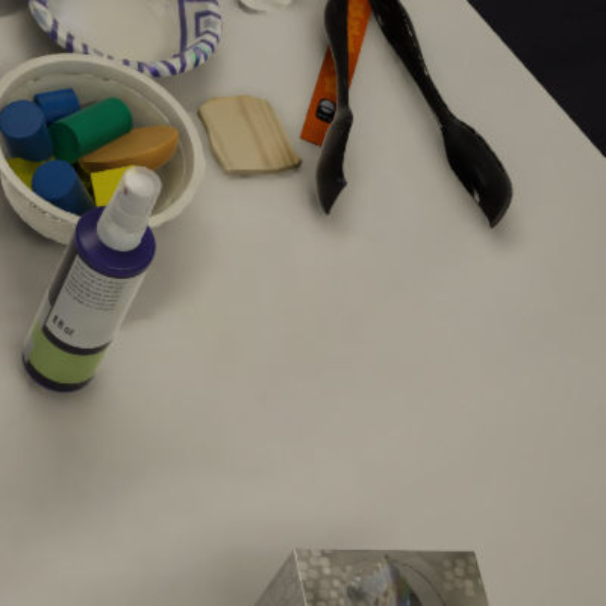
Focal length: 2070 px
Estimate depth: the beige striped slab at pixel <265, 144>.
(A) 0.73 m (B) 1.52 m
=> B
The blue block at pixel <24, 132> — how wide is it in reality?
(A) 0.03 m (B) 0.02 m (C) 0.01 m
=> A
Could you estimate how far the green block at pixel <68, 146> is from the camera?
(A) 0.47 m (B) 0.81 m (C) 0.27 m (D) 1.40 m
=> D
